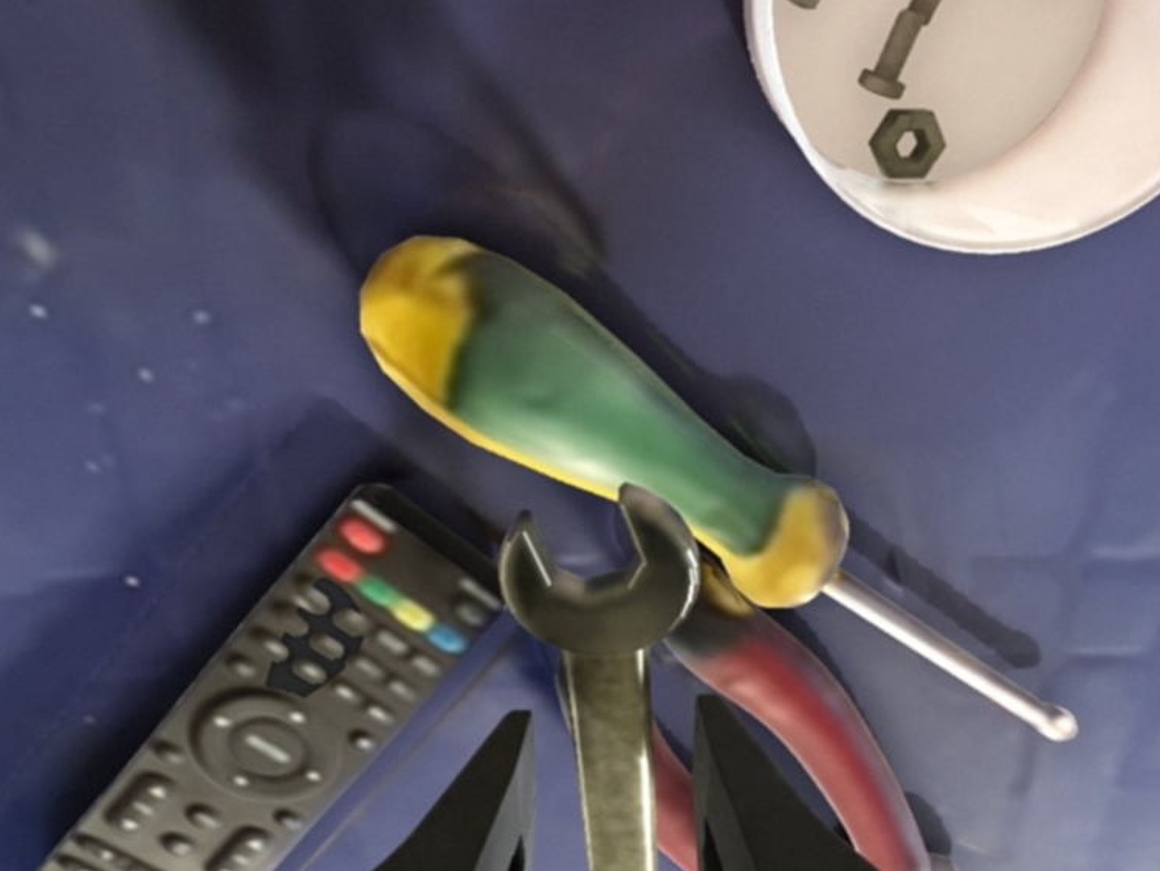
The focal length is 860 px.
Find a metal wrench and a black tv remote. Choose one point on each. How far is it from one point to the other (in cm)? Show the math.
Metal wrench: pixel (614, 741), depth ≈ 10.7 cm
Black tv remote: pixel (138, 856), depth ≈ 20.3 cm
Offset across the image ≈ 12.9 cm
Depth offset = 20.3 − 10.7 = 9.6 cm
Straight-line distance = √(offset across the image² + depth offset²) = √(12.9² + 9.6²) = 16.1 cm
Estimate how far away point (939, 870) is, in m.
0.22
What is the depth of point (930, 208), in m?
0.14
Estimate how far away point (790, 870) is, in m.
0.07
